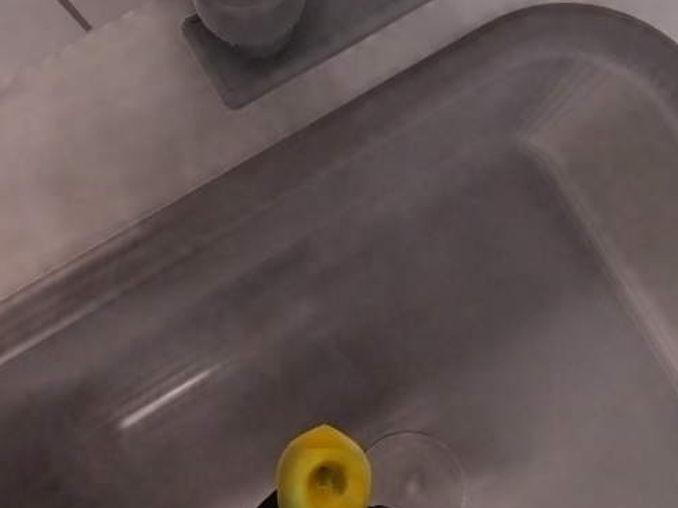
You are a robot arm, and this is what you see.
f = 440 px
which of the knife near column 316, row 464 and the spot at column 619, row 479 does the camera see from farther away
The spot at column 619, row 479

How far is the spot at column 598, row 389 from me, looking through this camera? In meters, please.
0.146 meters

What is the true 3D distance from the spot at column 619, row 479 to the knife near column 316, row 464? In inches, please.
4.5 inches

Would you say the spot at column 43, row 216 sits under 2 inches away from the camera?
Nope

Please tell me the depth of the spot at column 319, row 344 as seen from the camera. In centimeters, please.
14.6 centimeters

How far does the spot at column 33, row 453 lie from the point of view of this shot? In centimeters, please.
13.4 centimeters

